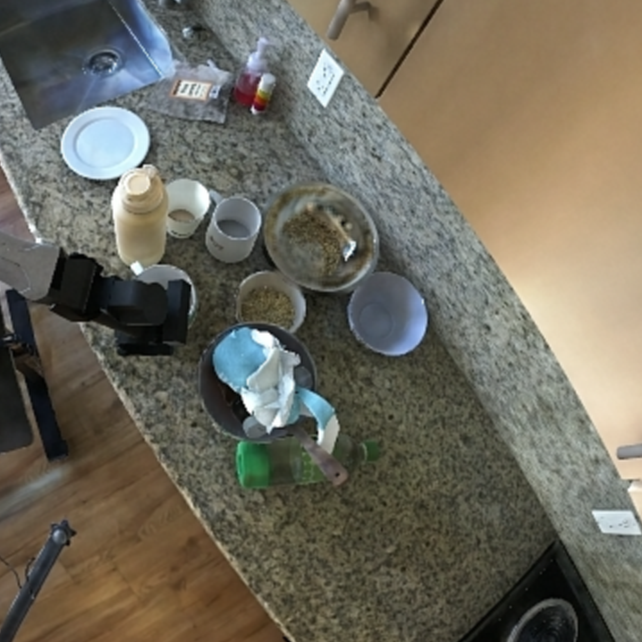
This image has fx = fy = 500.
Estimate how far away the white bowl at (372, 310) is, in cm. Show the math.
True span ≈ 15.6 cm
Edges: (361, 342), (415, 287)
Apparent span = sqrt((415 - 361)^2 + (342 - 287)^2) = 77 px
Distance = focal length * true span / apparent span = 500 * 15.6 / 77 = 101.3 cm
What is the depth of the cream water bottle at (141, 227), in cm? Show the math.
True span ≈ 8.3 cm
Edges: (114, 227), (165, 227)
Apparent span = 165 - 114 = 51 px
Distance = focal length * true span / apparent span = 500 * 8.3 / 51 = 81.4 cm
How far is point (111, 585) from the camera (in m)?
1.457
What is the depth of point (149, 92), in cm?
105.5
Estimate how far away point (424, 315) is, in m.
0.979
